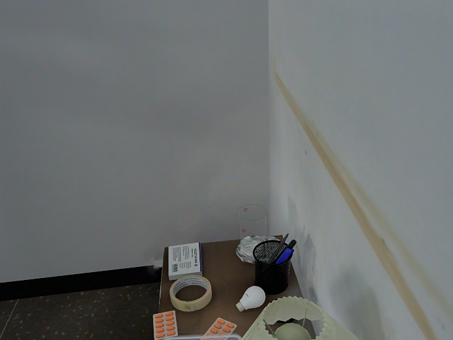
breadth of the tape roll (centimeters) = 8.9
nearest pick (the orange pill strip seen at (x=169, y=322), the clear container seen at (x=250, y=218)) = orange pill strip
sensor-to-black mesh pen holder distance (centimeters) = 87.7
